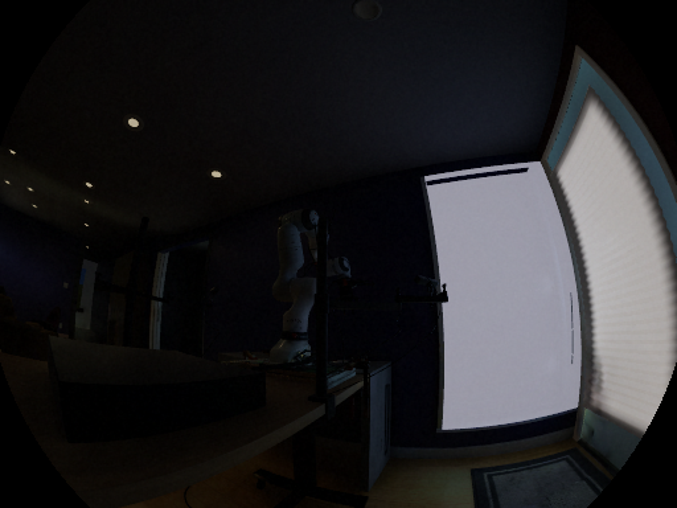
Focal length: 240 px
the spot at pixel (417,310) depth (m)	1.553
closer to viewer the spot at pixel (239,168) vs the spot at pixel (450,70)	spot at pixel (450,70)
the spot at pixel (333,438)/the spot at pixel (471,427) farther from lens	spot at pixel (333,438)
depth of the spot at pixel (263,28) (m)	0.755
